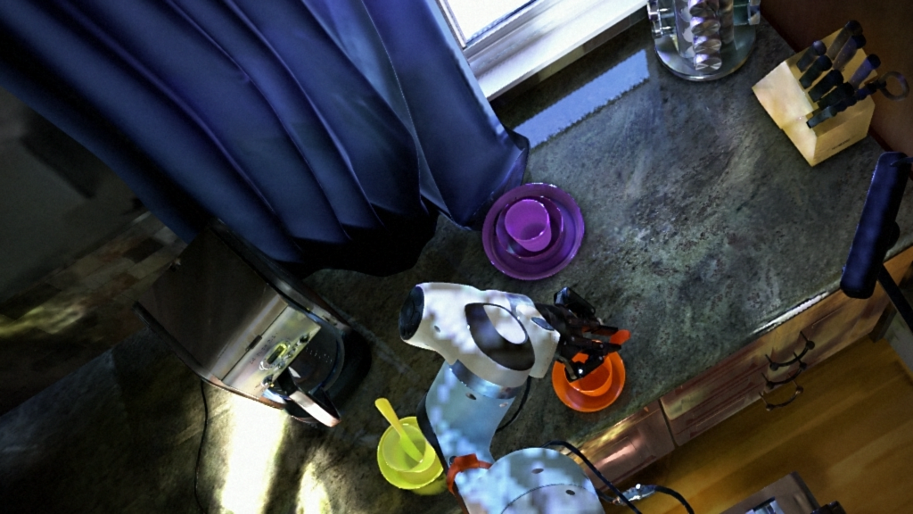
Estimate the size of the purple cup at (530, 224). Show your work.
True size ~ 9.7 cm
Edges: (512, 206), (549, 243)
Size in the image = sqrt((549 - 512)**2 + (243 - 206)**2) = 52 px
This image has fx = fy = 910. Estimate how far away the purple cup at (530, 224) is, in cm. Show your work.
Depth = focal length * true size / size in the image = 910 * 9.7 / 52 = 169.8 cm
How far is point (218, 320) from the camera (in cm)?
135.4
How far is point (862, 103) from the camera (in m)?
1.43
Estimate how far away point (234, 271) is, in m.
1.37
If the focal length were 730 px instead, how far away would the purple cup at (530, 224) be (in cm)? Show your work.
Depth = focal length * true size / size in the image = 730 * 9.7 / 52 = 136.2 cm
